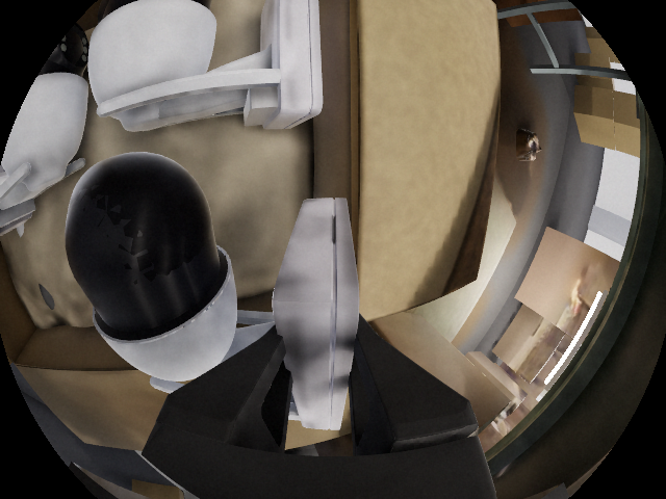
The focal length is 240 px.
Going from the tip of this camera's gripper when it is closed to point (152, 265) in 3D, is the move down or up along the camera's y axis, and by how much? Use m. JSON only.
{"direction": "up", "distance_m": 0.026}

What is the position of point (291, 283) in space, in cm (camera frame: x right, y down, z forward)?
(-1.3, 1.1, 7.6)

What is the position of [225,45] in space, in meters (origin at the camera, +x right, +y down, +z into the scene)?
(-0.108, -0.206, 0.157)

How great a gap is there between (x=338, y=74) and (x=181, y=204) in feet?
0.50

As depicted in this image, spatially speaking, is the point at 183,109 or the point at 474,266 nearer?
the point at 183,109

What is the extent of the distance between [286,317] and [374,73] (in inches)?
6.78

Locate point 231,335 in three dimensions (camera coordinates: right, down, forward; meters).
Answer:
(-0.071, 0.060, 0.149)

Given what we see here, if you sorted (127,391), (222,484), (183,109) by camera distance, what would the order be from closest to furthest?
(222,484), (183,109), (127,391)

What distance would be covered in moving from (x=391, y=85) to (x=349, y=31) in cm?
5.5

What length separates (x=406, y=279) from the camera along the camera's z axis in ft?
0.76

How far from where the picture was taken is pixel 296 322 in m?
0.07

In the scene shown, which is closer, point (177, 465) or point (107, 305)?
point (177, 465)

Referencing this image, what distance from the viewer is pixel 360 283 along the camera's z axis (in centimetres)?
21.4

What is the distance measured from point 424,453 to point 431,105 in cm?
21.6

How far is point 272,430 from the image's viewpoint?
0.07m

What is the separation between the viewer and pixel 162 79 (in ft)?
0.32

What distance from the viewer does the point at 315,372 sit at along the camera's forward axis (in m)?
0.09

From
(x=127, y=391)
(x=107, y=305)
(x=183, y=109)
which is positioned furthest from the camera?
(x=127, y=391)

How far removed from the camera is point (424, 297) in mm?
255

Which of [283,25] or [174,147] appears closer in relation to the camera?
[283,25]

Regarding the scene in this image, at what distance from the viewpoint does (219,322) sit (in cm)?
12.6

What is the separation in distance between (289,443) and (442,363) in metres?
0.60

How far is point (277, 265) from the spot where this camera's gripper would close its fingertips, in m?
0.19

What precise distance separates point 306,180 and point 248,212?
0.07 metres

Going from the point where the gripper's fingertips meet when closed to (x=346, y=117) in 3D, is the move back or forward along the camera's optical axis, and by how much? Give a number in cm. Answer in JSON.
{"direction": "forward", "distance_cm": 4.8}

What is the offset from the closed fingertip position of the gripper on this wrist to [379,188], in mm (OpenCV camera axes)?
(42, -81, 68)

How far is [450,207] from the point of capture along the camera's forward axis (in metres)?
0.21
